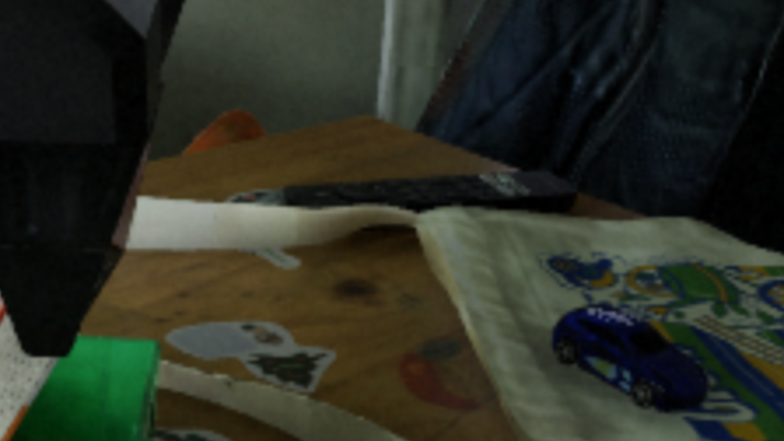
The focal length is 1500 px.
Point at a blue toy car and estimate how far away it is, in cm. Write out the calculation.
Position in the image: (645, 383)
Endpoints: (560, 317), (706, 400)
Span in pixels = √((706 - 560)² + (400 - 317)²) = 168 px
Physical span ≈ 6.9 cm
Distance from the camera = focal length × physical span / span in pixels = 1500 × 6.9 / 168 = 61.6 cm
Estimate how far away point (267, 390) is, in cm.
54.6
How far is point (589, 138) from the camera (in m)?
1.05
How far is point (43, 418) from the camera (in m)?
0.48
